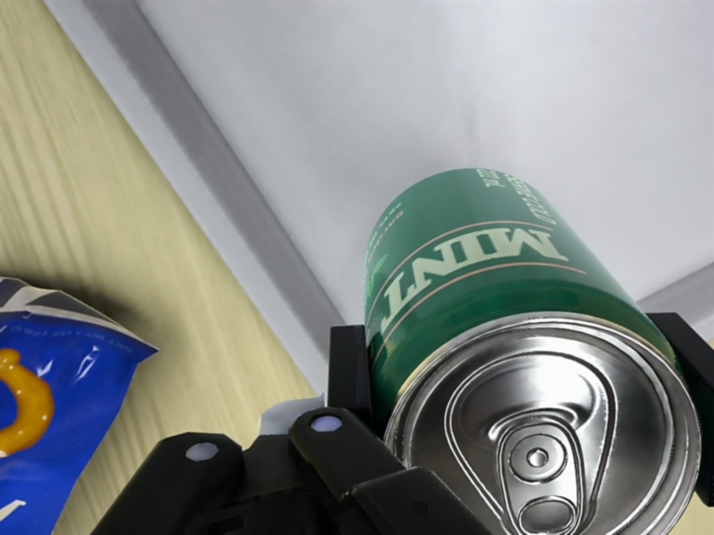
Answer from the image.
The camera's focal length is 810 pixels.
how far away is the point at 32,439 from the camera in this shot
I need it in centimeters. The depth of the point at 32,439 is 26.2 cm.
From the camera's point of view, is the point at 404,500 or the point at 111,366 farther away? Of the point at 111,366 and the point at 404,500, the one sitting further away is the point at 111,366.
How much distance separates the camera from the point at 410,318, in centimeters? The point at 410,318 sits 14.3 cm from the camera.
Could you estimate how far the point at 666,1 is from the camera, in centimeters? From where the picture was taken, the point at 666,1 is about 26.0 cm away.
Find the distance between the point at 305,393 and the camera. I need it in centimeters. From where the picture was taken, the point at 305,393 is about 31.1 cm away.
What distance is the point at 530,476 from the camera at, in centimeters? The depth of the point at 530,476 is 13.9 cm.
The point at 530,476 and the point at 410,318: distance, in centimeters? The 3D distance between the point at 530,476 and the point at 410,318 comes to 3.4 cm.
